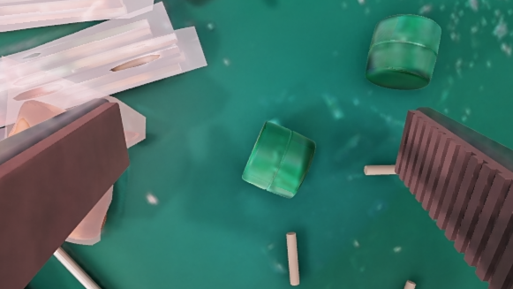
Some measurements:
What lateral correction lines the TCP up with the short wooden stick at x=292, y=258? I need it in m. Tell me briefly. Close to 0.015 m right.
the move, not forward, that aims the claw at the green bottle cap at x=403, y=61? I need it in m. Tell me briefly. Move the gripper 0.064 m right and 0.012 m up.
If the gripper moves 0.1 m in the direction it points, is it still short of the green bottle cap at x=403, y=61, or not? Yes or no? No
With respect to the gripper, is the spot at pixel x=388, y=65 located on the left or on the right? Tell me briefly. Right, I think.
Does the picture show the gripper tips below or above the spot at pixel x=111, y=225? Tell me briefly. The gripper tips appear above the spot at pixel x=111, y=225 in the picture.
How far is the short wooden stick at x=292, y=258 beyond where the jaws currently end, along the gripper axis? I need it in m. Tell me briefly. About 0.038 m.
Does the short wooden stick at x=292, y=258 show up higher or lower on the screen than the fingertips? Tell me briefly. In the image, the short wooden stick at x=292, y=258 appears lower than the fingertips.
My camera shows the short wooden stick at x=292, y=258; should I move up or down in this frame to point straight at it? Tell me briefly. Should be down.
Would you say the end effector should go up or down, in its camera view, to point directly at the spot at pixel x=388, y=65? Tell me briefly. Should be up.
